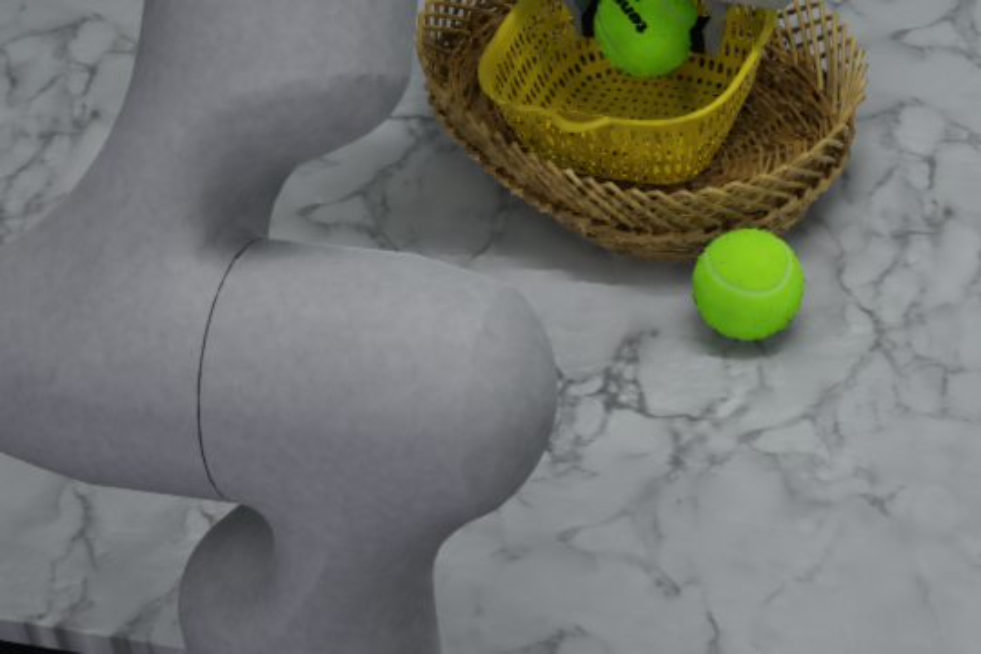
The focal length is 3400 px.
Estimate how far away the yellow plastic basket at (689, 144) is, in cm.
199.1
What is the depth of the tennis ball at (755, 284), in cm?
191.2
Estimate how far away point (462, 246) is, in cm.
201.7
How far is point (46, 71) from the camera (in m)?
2.208
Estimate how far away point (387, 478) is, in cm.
134.5
